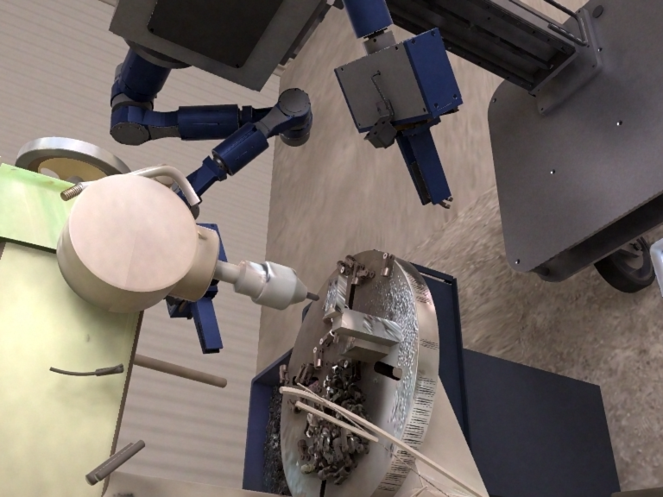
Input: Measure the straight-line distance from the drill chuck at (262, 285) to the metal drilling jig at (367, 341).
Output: Around 16.9 cm.
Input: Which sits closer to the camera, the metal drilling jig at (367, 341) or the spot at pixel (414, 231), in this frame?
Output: The metal drilling jig at (367, 341).
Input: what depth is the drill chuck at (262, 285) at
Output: Around 78.4 cm.
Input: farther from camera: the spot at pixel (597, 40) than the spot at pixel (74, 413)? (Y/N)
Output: Y.
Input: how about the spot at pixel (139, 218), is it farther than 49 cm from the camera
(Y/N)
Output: Y.
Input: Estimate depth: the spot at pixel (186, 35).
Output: Around 110.1 cm.
